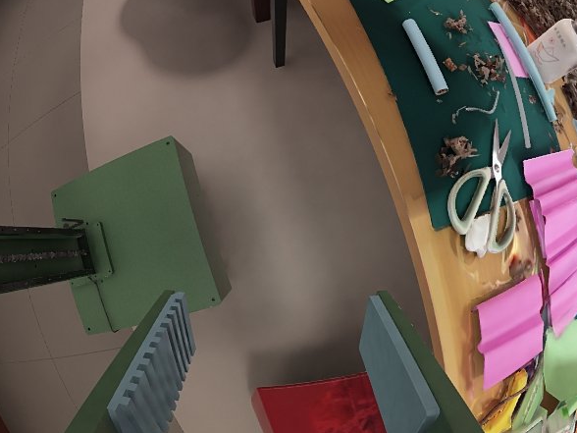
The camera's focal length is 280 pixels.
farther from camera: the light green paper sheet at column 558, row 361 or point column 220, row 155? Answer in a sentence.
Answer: That would be point column 220, row 155.
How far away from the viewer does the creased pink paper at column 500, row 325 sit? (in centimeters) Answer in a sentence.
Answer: It's 25.2 cm away.
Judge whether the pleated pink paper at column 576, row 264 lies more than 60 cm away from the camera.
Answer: nope
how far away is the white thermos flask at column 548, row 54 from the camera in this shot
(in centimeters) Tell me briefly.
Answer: 25.2 cm from the camera.
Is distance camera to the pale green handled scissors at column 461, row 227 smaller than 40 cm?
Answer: yep
